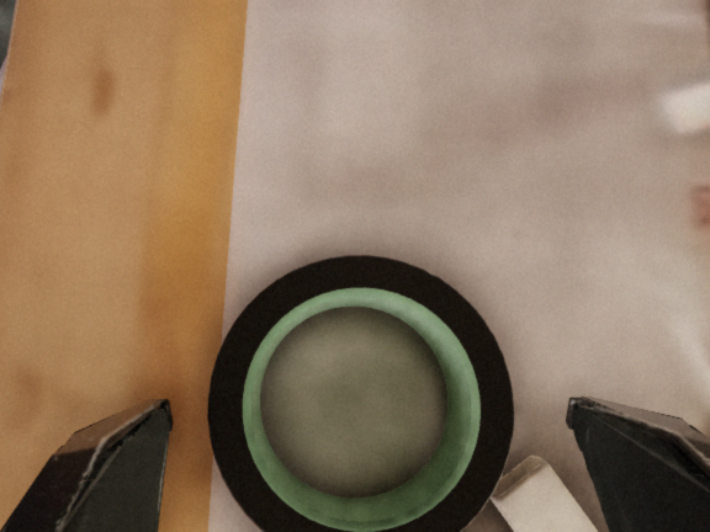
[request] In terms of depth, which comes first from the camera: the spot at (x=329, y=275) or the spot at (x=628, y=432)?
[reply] The spot at (x=628, y=432).
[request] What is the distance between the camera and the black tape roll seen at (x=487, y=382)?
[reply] 4.2 inches.
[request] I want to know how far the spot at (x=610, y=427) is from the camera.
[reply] 3.7 inches.
